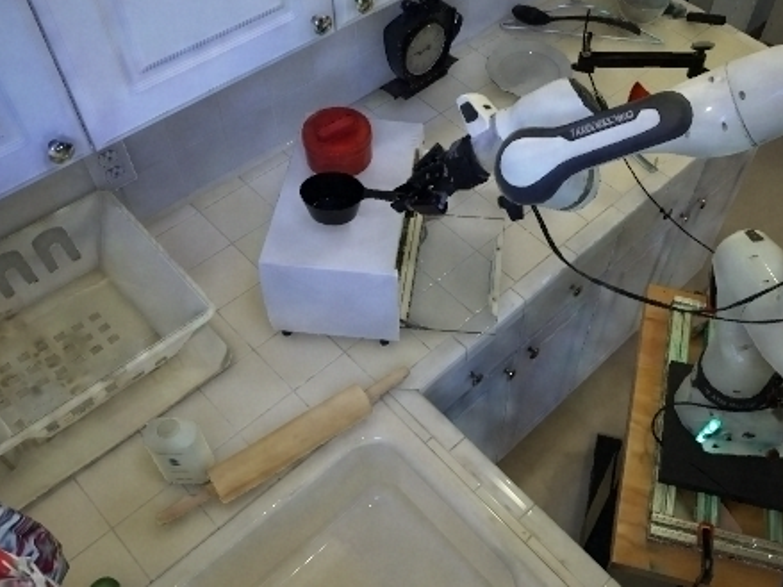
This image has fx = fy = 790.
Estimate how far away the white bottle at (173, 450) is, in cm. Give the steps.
True span ~ 9.2 cm
Opposite edges: (148, 450), (210, 450)
Span in the image = 210 - 148 = 62 px
Distance from the camera = focal length * true span / span in the image = 790 * 9.2 / 62 = 117.2 cm
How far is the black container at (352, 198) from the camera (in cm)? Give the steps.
True span ~ 15.4 cm
Opposite edges: (301, 198), (397, 198)
Span in the image = 397 - 301 = 96 px
Distance from the camera = focal length * true span / span in the image = 790 * 15.4 / 96 = 126.7 cm
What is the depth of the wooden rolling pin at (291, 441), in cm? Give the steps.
True span ~ 44.1 cm
Opposite edges: (157, 521), (410, 372)
Span in the image = sqrt((410 - 157)**2 + (521 - 372)**2) = 294 px
Distance from the camera = focal length * true span / span in the image = 790 * 44.1 / 294 = 118.5 cm
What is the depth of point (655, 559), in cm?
132.8
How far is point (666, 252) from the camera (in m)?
2.115
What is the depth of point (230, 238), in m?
1.532
